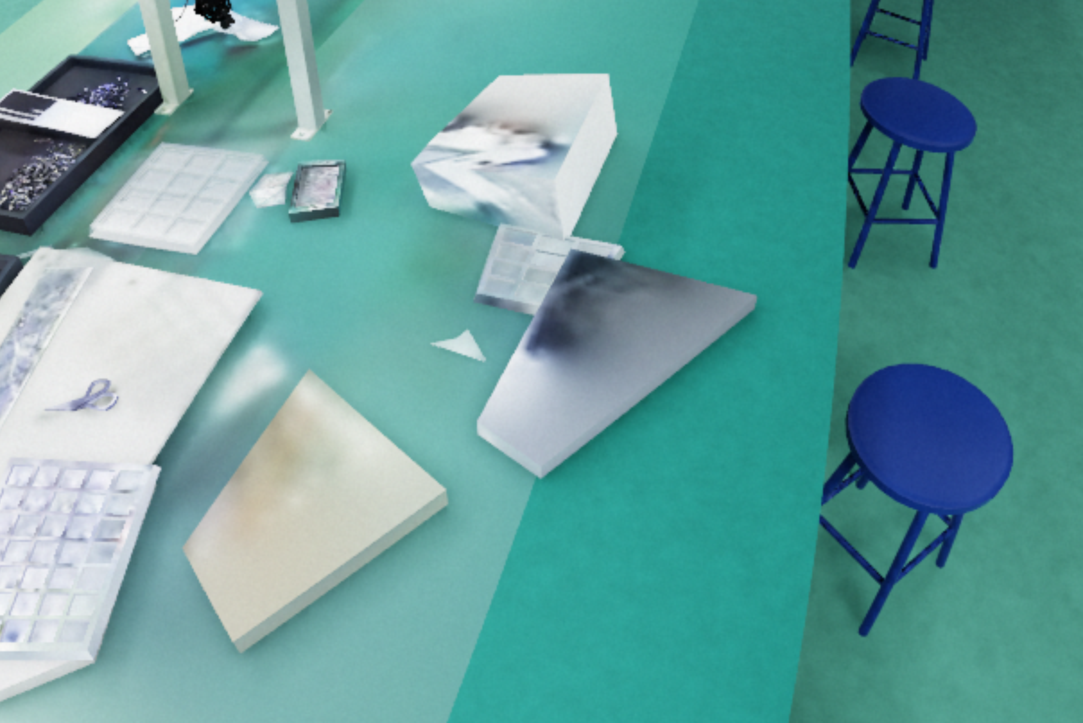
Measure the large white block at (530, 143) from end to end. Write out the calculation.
Real size ~ 24.5 cm
Edge pixels: (452, 121), (602, 164)
Apparent size = sqrt((602 - 452)**2 + (164 - 121)**2) = 156 px
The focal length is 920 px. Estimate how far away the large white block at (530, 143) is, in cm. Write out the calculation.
Depth = focal length * real size / apparent size = 920 * 24.5 / 156 = 144.5 cm
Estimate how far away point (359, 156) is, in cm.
146.9
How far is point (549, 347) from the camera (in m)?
1.153
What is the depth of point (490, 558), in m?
0.983
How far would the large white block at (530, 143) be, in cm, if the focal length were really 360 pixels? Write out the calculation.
Depth = focal length * real size / apparent size = 360 * 24.5 / 156 = 56.5 cm
